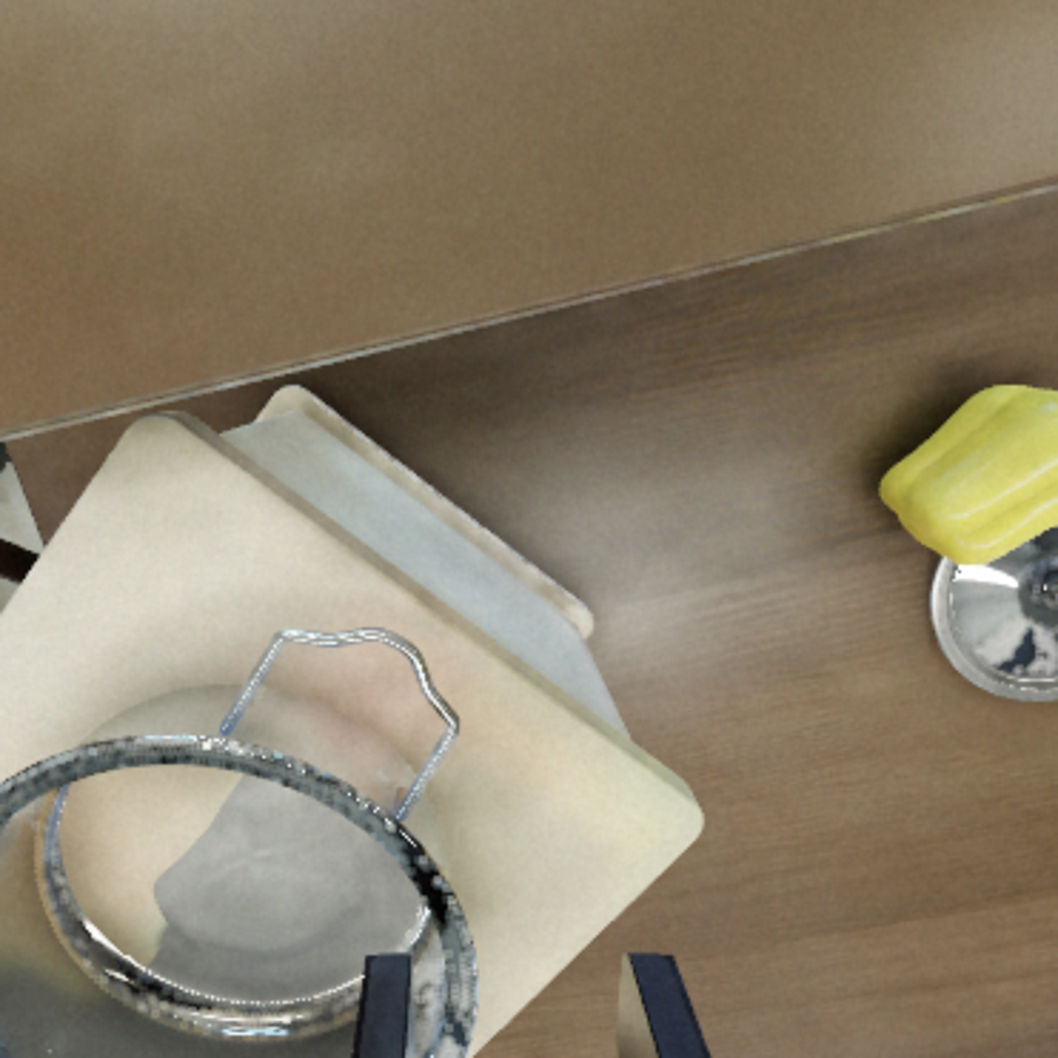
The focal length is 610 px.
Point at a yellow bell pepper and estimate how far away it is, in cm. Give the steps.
Pixel: (999, 480)
Edge pixels: (975, 396), (1038, 533)
Size in pixels = √((1038 − 975)² + (533 − 396)²) = 151 px
Real size ≈ 4.9 cm
Depth = focal length × real size / size in pixels = 610 × 4.9 / 151 = 19.8 cm
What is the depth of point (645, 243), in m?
0.093
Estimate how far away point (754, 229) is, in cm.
9.2
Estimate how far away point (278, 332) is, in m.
0.096
